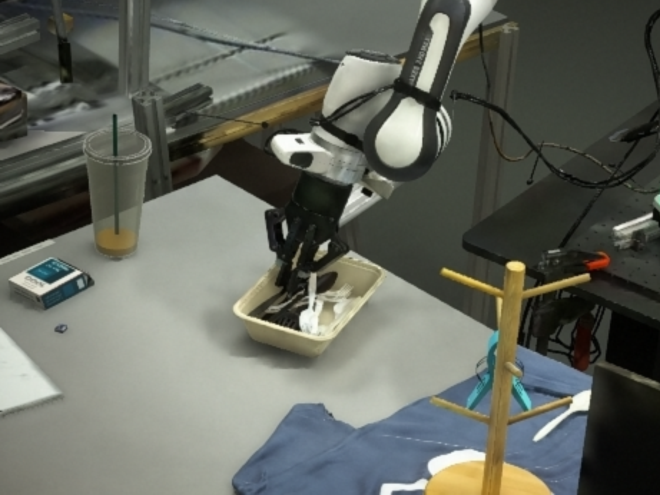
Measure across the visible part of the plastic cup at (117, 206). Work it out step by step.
True span: about 7.3 cm
Edges: (91, 206), (143, 207)
Span in the image = sqrt((143 - 91)^2 + (207 - 206)^2) = 52 px
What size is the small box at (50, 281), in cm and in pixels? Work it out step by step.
True span: about 9.5 cm
Edges: (20, 298), (78, 268)
Span in the image = sqrt((78 - 20)^2 + (298 - 268)^2) = 65 px
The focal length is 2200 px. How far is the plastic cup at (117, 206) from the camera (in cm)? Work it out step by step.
Distance from the camera = focal length * true span / span in the image = 2200 * 7.3 / 52 = 308.8 cm
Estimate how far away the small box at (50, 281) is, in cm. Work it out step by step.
Distance from the camera = focal length * true span / span in the image = 2200 * 9.5 / 65 = 321.5 cm
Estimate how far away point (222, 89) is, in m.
3.71
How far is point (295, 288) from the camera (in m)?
3.09
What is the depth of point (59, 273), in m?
3.09
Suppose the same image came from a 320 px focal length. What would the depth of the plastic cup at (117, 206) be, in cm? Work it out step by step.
Distance from the camera = focal length * true span / span in the image = 320 * 7.3 / 52 = 44.9 cm
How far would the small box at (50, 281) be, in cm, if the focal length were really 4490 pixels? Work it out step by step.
Distance from the camera = focal length * true span / span in the image = 4490 * 9.5 / 65 = 656.2 cm
